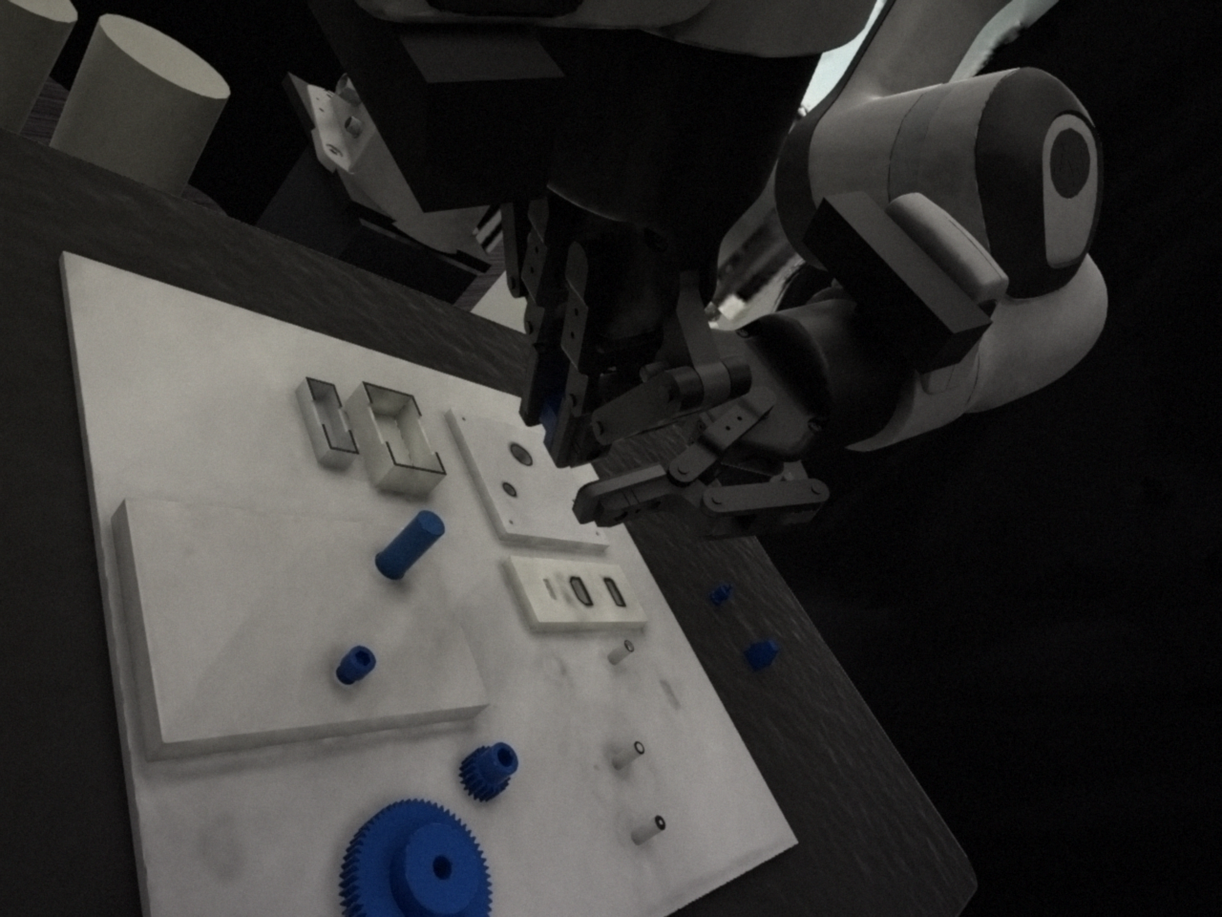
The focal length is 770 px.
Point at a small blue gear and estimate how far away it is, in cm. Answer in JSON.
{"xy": [495, 766], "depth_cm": 33.7}
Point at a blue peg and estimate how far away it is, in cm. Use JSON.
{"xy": [420, 536], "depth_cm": 36.4}
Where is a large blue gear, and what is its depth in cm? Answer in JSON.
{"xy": [410, 875], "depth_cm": 27.6}
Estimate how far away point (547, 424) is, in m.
0.31
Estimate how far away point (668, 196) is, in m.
0.18
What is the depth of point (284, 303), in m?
0.51
